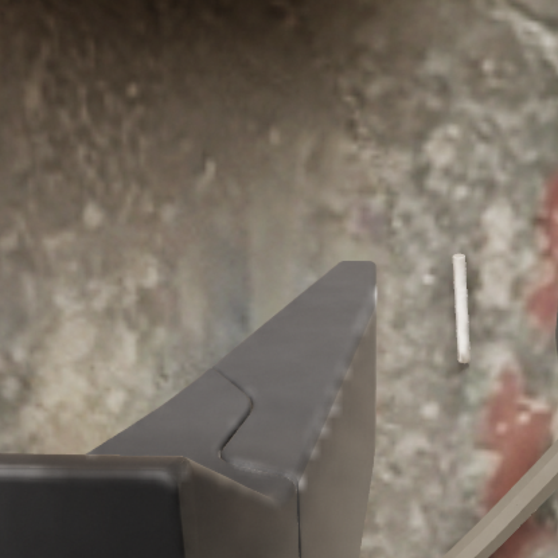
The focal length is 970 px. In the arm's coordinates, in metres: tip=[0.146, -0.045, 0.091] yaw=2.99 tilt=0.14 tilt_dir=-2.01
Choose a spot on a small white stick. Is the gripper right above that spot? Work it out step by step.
Small white stick: pixel (461, 335)
Going straight down, the gripper lands at: (405, 132)
Gap right in the image ≈ 0.013 m
Gap up in the image ≈ -0.046 m
Image right, in the arm's axes = (cos(yaw), sin(yaw)) = (cos(2.99), sin(2.99)) = (-0.989, 0.151)
Image up, in the arm's axes = (-sin(yaw), cos(yaw)) = (-0.151, -0.989)
Move = gap right × image right + gap up × image up = 0.013 × (-0.989, 0.151) + (-0.046) × (-0.151, -0.989) = (-0.006, 0.047) m
New position = tip + move = (0.146, -0.045) + (-0.006, 0.047) = (0.140, 0.002) m
Length of the move = √((-0.006)² + 0.047²) = 0.047 m
Lined up (within 0.02 m)? 0.047 ≥ 0.02, so no
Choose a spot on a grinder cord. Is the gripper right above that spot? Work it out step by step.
Grinder cord: pixel (514, 514)
Going straight down, the gripper lands at: (405, 132)
Gap right in the image ≈ 0.025 m
Gap up in the image ≈ -0.084 m
Image right, in the arm's axes = (cos(yaw), sin(yaw)) = (cos(2.99), sin(2.99)) = (-0.989, 0.151)
Image up, in the arm's axes = (-sin(yaw), cos(yaw)) = (-0.151, -0.989)
Move = gap right × image right + gap up × image up = 0.025 × (-0.989, 0.151) + (-0.084) × (-0.151, -0.989) = (-0.012, 0.087) m
New position = tip + move = (0.146, -0.045) + (-0.012, 0.087) = (0.134, 0.042) m
Length of the move = √((-0.012)² + 0.087²) = 0.088 m
Lined up (within 0.02 m)? 0.088 ≥ 0.02, so no
